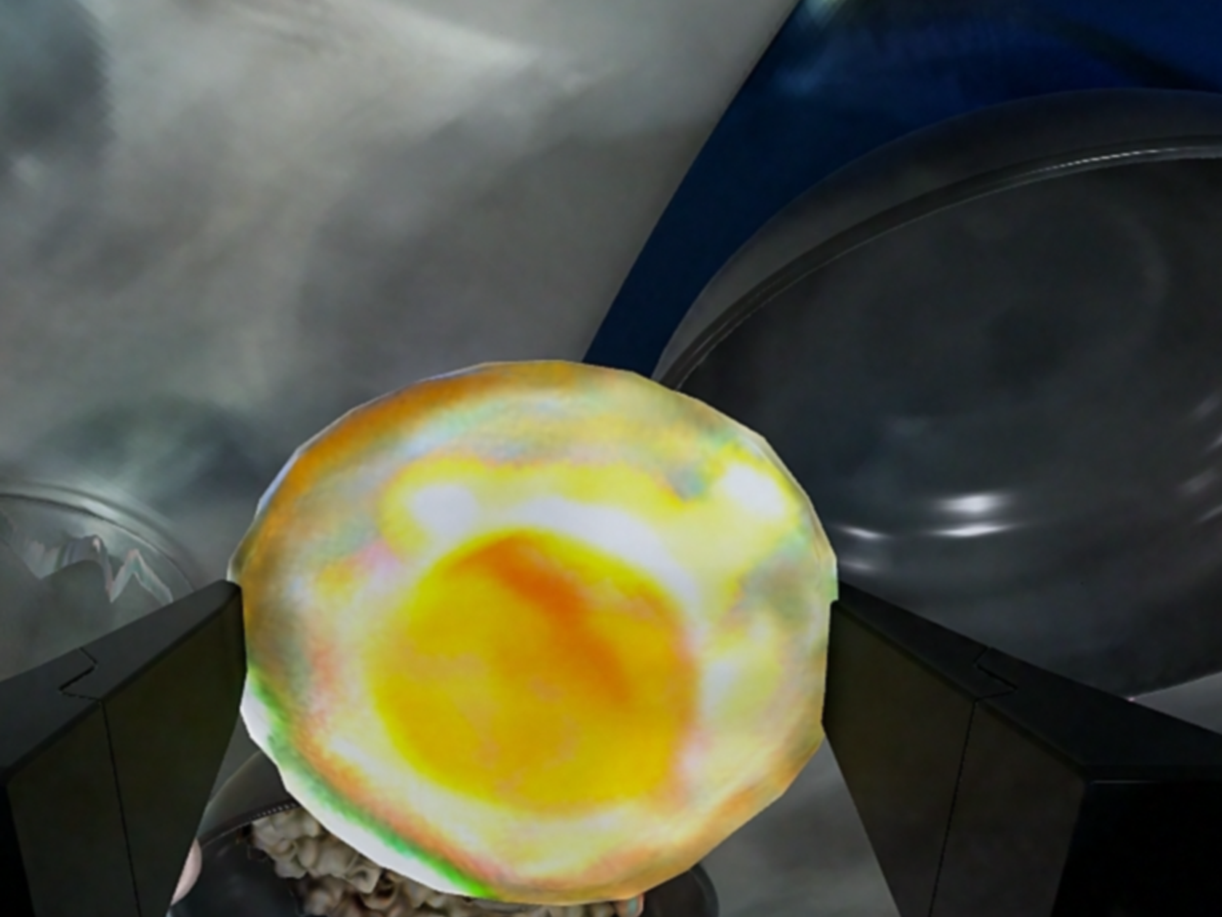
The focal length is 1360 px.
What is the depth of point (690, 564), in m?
0.173
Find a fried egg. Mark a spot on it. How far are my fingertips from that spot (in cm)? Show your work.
Where the fingertips would meet: at (530, 600), depth: about 19.1 cm
Fried egg: at (519, 663), depth: about 18.0 cm
Forward = object depth - fingertip depth = 18.0 - 19.1 = -1.1 cm
Right of the fingertips: about -0.2 cm
Down from the fingertips: about 0.7 cm
Straight-line distance = sqrt(forward^2 + right^2 + down^2) = sqrt((-1.1)^2 + (-0.2)^2 + 0.7^2) = 1.3 cm
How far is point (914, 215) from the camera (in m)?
0.242
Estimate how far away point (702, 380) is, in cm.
34.0
